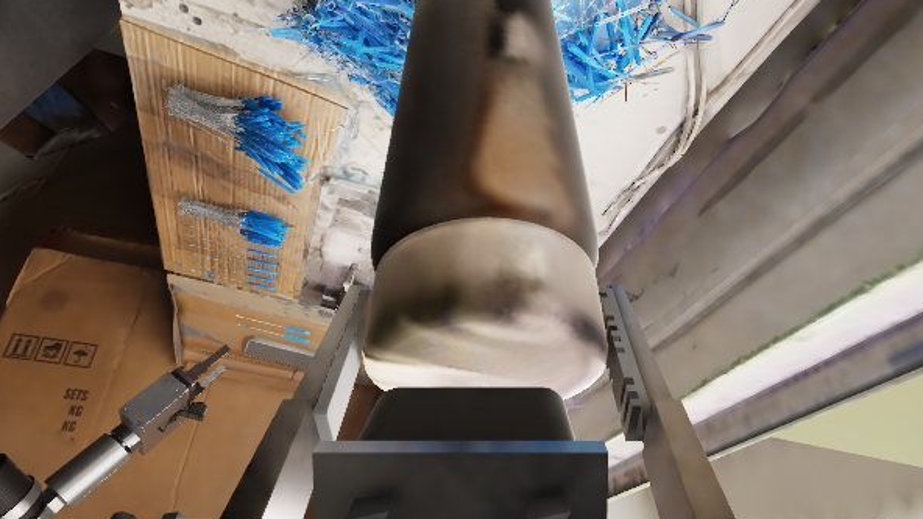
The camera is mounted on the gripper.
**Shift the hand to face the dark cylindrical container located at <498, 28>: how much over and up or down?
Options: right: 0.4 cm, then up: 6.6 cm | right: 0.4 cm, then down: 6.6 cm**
right: 0.4 cm, then up: 6.6 cm

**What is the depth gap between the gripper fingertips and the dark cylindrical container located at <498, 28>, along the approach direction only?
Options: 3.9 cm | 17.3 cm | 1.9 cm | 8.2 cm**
8.2 cm

